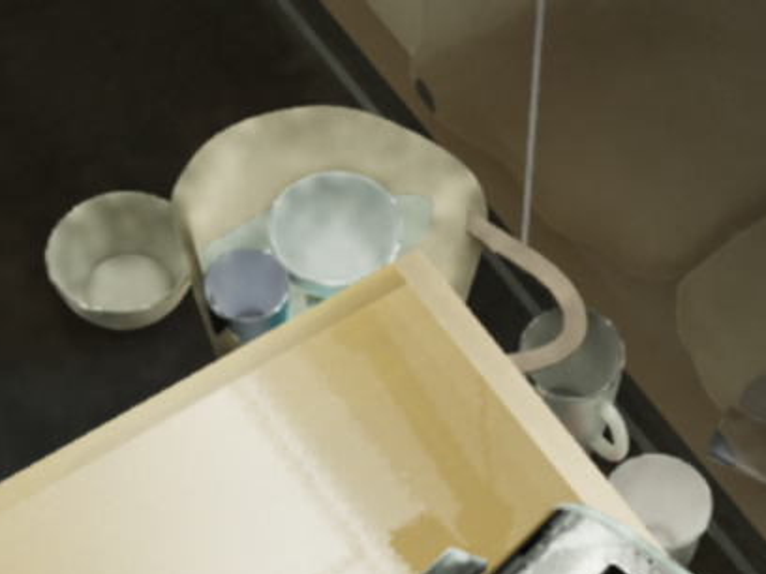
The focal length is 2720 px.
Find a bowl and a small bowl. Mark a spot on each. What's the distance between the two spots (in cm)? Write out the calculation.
Bowl: at (119, 282), depth: about 248.6 cm
Small bowl: at (327, 241), depth: about 231.7 cm
Difference in the image plane: about 19.7 cm
Depth difference = 248.6 - 231.7 = 16.9 cm
Straight-line distance = sqrt(difference in the image plane^2 + depth difference^2) = sqrt(19.7^2 + 16.9^2) = 26.0 cm
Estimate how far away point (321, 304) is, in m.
1.542
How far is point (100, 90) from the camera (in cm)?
259.1
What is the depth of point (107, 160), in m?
2.555
